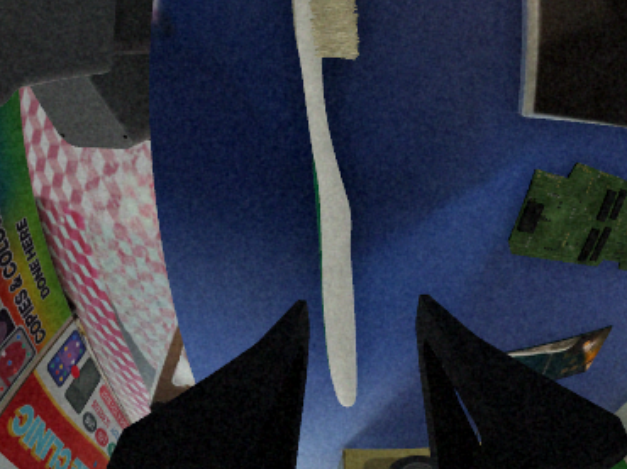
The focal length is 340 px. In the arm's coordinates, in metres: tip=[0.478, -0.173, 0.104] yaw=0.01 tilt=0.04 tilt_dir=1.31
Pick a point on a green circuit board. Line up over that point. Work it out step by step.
Green circuit board: at (600, 220)
Spot straight below the gripper: (360, 277)
Gap right in the image ≈ 0.102 m
Gap up in the image ≈ 0.023 m
Image right, in the arm's axes = (cos(yaw), sin(yaw)) = (cos(0.01), sin(0.01)) = (1.000, 0.010)
Image up, in the arm's axes = (-sin(yaw), cos(yaw)) = (-0.010, 1.000)
Move = gap right × image right + gap up × image up = 0.102 × (1.000, 0.010) + 0.023 × (-0.010, 1.000) = (0.102, 0.024) m
Goal = tip + move = (0.478, -0.173) + (0.102, 0.024) = (0.580, -0.149) m
Length of the move = √(0.102² + 0.024²) = 0.105 m
Already lined up (within 0.02 m)? 0.105 ≥ 0.02, so no
